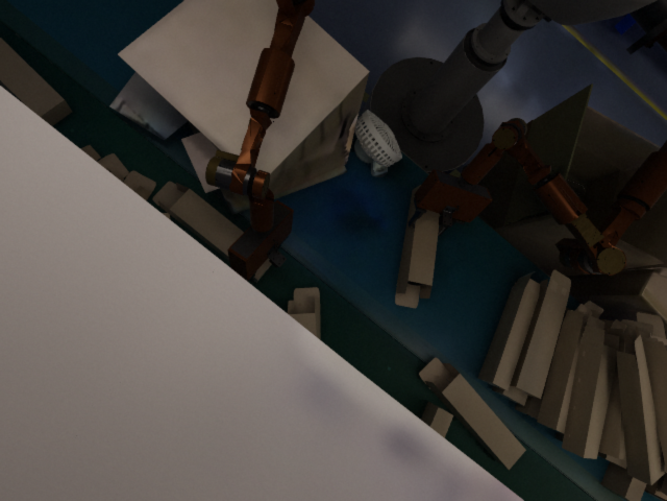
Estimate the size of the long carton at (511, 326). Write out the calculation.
Actual size ≈ 30.8 cm
Endpoints: (492, 384), (529, 273)
Size in the image = √((529 − 492)² + (384 − 273)²) = 117 px
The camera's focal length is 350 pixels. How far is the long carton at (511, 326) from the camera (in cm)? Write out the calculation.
Depth = focal length × actual size / size in the image = 350 × 30.8 / 117 = 92.1 cm
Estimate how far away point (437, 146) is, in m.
1.551
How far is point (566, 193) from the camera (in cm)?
71.4
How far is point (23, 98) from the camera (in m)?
0.786
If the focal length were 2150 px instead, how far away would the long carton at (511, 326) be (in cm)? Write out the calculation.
Depth = focal length × actual size / size in the image = 2150 × 30.8 / 117 = 566.0 cm
